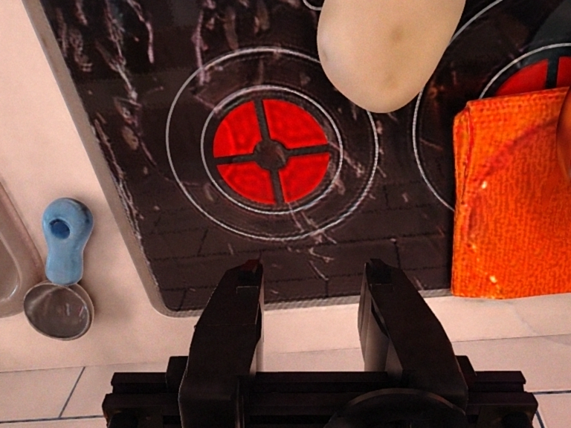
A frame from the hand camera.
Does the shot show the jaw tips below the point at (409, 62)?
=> Yes
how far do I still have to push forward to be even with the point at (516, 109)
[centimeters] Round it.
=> 6 centimeters
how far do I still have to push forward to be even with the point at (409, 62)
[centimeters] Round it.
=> 4 centimeters
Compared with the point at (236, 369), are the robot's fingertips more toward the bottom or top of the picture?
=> Top
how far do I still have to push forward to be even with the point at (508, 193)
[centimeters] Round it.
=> 7 centimeters
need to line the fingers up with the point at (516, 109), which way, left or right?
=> Right
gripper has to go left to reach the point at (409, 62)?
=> No
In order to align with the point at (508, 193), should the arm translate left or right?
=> Right
